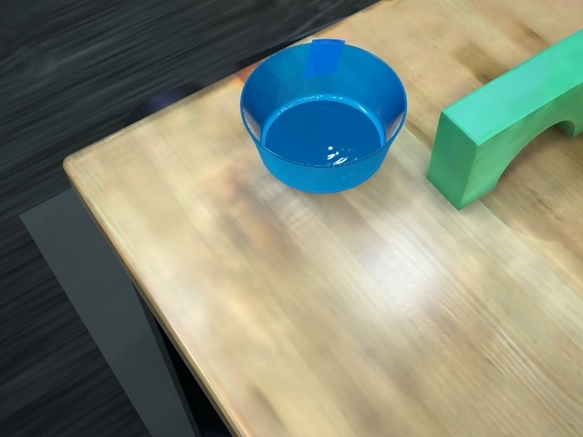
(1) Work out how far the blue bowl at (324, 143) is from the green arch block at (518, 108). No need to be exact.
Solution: roughly 6 in
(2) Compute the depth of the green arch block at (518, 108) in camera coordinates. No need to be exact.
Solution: roughly 19 in
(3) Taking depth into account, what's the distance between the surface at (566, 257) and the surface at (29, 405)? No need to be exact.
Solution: roughly 49 in
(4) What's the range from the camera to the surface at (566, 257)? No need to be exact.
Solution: roughly 20 in
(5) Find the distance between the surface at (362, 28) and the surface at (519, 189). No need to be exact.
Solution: roughly 8 in
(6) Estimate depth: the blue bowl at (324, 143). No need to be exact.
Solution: roughly 22 in
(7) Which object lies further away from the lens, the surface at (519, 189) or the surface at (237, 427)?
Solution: the surface at (519, 189)
